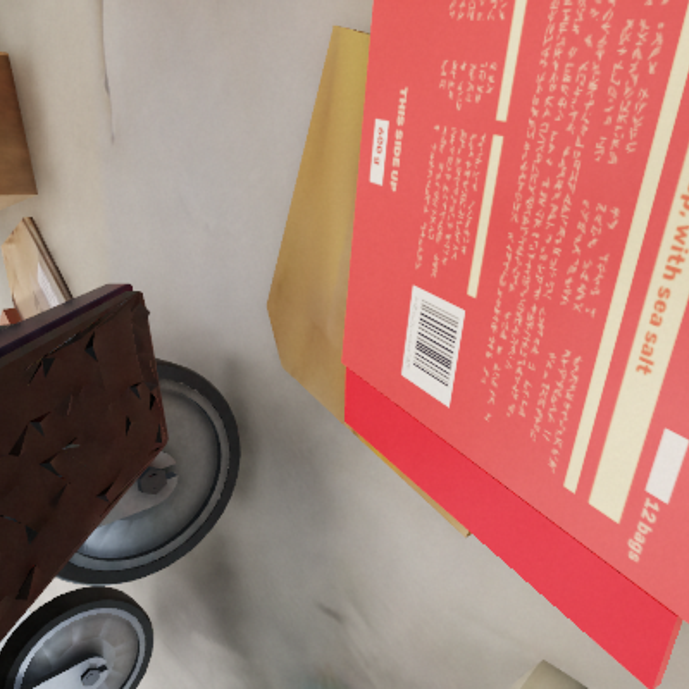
which direction should the robot hand go, and how much, to face the spot at pixel (503, 140) straight on
=> 2.7 cm to the right, 3.1 cm up
which direction should the robot hand go, and how much, to face the spot at pixel (431, 155) straight on
=> 0.1 cm to the left, 2.3 cm up
how much further does the gripper need to advance to be level with the spot at pixel (431, 155)
=> 19.5 cm
How much farther forward along the approach axis is the spot at pixel (503, 140) than the fingertips?
=> 16.1 cm
